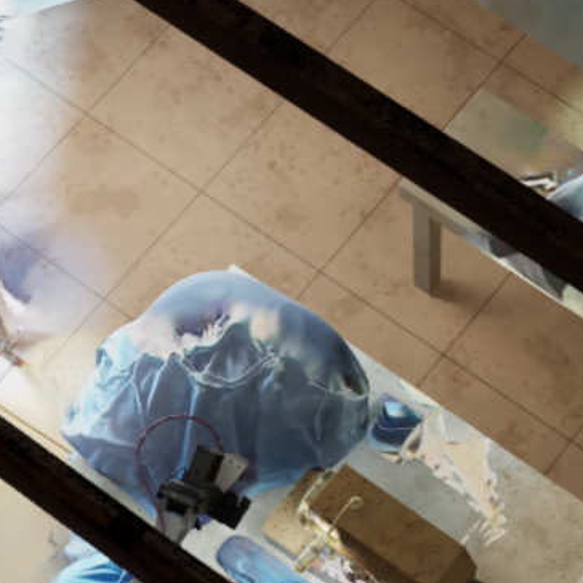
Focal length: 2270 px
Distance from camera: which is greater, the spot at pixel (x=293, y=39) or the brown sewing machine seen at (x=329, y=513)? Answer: the brown sewing machine seen at (x=329, y=513)
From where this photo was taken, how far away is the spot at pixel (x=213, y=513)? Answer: 4.4 m
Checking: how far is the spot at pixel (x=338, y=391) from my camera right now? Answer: 4.7 m
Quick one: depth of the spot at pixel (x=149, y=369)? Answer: 4.7 m
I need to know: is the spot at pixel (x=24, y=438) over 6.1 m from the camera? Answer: no
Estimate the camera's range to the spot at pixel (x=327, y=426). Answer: 4.7 m
